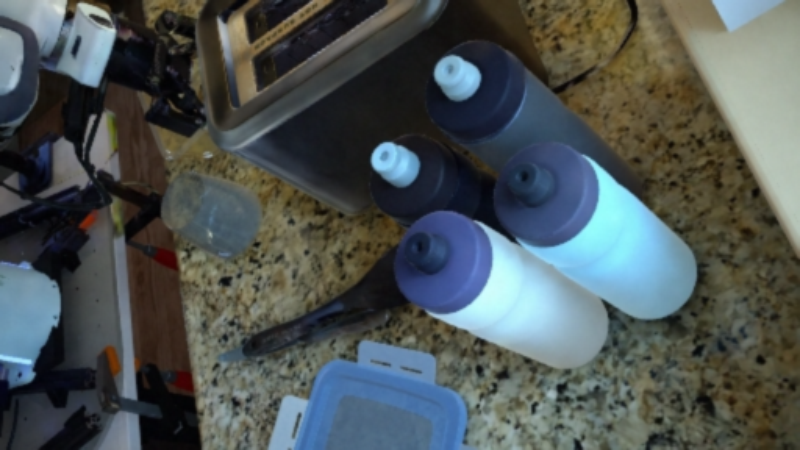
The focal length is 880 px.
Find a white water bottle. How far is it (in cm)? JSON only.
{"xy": [561, 216], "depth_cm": 52.3}
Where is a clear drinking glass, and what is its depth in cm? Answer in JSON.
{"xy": [224, 230], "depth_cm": 93.1}
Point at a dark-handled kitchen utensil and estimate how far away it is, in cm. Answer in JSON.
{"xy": [367, 296], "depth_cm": 84.8}
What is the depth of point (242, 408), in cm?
91.2
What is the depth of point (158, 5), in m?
1.233
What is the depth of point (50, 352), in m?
1.192
